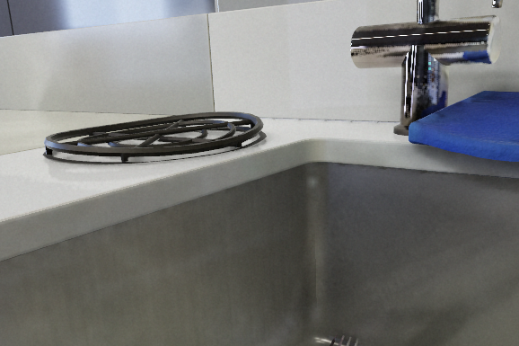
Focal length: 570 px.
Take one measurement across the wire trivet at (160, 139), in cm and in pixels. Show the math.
True size ≈ 15.9 cm
Endpoints: (43, 154), (263, 126)
Size in the image = sqrt((263 - 43)^2 + (154 - 126)^2) = 222 px
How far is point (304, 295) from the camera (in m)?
0.468
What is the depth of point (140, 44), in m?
0.660
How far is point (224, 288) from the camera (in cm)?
38.6
